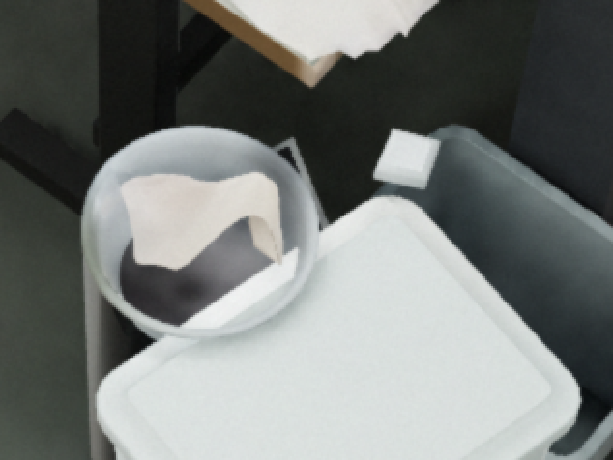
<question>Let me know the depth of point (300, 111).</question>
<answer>approximately 4.11 m</answer>
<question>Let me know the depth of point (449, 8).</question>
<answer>approximately 4.19 m</answer>
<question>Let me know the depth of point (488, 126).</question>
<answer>approximately 4.11 m</answer>
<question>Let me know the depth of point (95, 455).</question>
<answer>approximately 3.81 m</answer>
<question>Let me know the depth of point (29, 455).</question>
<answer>approximately 3.85 m</answer>
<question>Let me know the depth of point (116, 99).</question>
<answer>approximately 3.70 m</answer>
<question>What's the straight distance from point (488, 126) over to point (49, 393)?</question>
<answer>approximately 0.69 m</answer>
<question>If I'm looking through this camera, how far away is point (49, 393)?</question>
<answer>approximately 3.89 m</answer>
